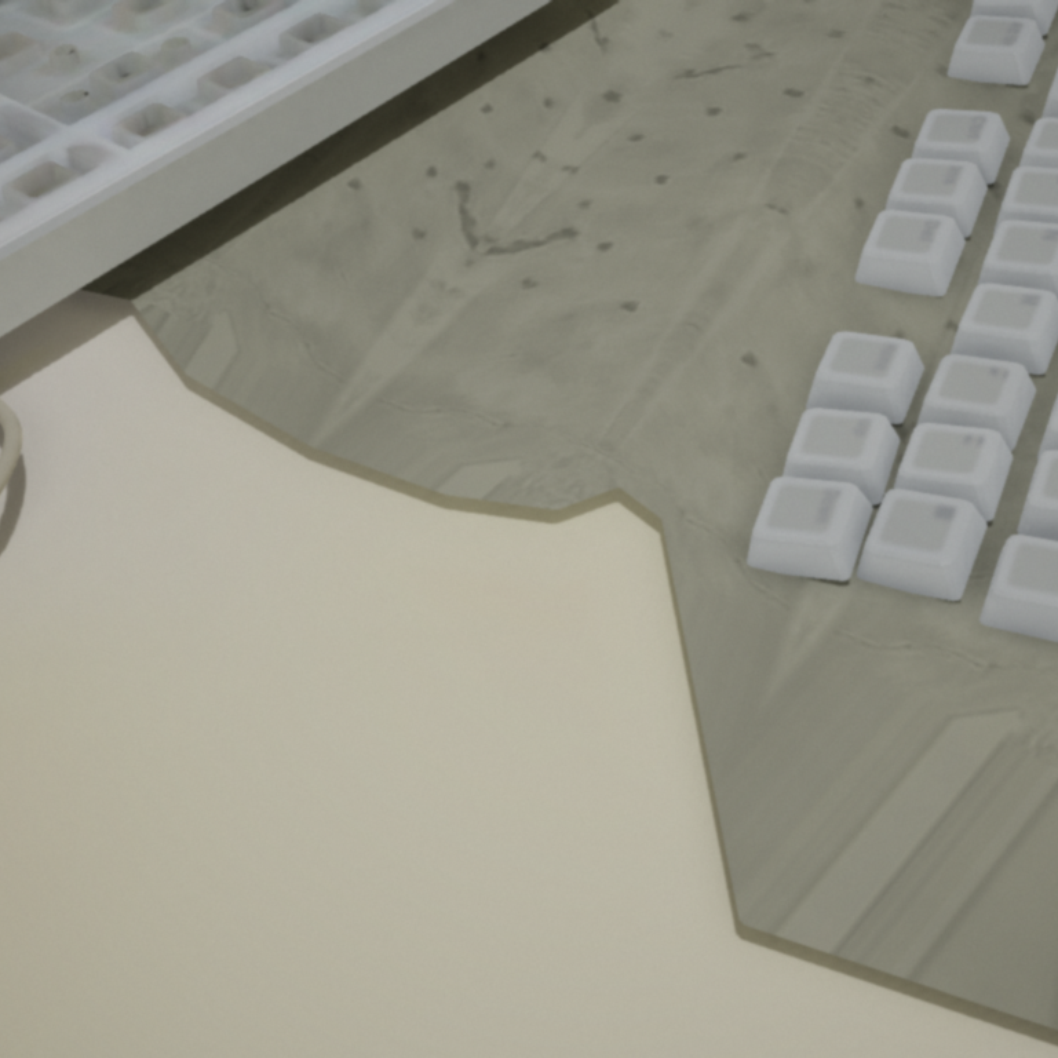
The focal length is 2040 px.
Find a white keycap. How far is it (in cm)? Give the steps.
Location: (923, 564)
Edges: (870, 528), (976, 556)
Apparent size = sqrt((976 - 870)**2 + (556 - 528)**2) = 110 px
True size ~ 1.6 cm
Distance from the camera = focal length * true size / apparent size = 2040 * 1.6 / 110 = 29.7 cm
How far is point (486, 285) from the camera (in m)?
0.358
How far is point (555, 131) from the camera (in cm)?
39.0
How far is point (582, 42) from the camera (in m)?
0.412
